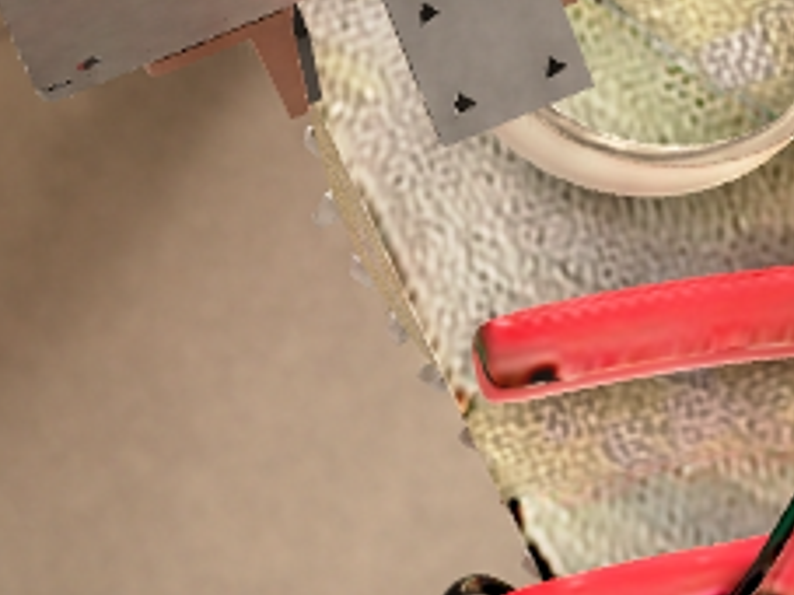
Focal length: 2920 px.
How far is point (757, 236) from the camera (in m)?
0.601
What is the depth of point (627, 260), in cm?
60.1
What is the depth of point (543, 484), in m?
0.596
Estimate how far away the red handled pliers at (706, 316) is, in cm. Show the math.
True size ≈ 1.8 cm
Edge pixels: (701, 277), (713, 365)
Size in pixels = sqrt((713 - 701)^2 + (365 - 277)^2) = 89 px
Distance from the camera = focal length * true size / size in pixels = 2920 * 1.8 / 89 = 59.1 cm
